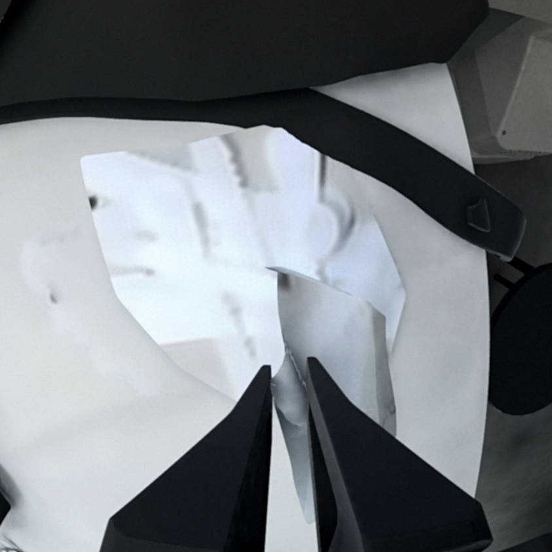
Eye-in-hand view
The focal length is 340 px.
Can you tell how far pixel (x=40, y=98) is from the camera in centimeters?
14.9cm
Find the depth of pixel (x=300, y=12). Measure in centimeters.
13.5cm
distance pixel (x=300, y=12) and pixel (x=339, y=196)
Measure in centimeters.
10.7cm
Depth to pixel (x=339, y=196), please. Measure in centimeters.
18.9cm
is the camera less than 10cm away from pixel (x=276, y=358)
no
